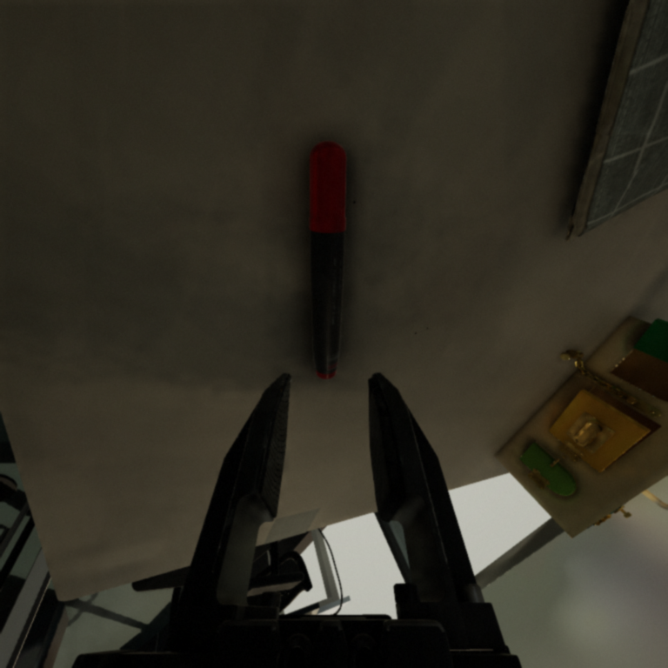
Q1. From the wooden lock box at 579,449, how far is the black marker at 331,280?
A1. They're about 48.1 cm apart.

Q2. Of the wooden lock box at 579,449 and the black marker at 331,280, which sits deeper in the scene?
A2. The wooden lock box is farther.

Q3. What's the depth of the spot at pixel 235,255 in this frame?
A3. I'd say 12.3 cm.

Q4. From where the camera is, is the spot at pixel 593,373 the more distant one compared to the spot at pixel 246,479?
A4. Yep

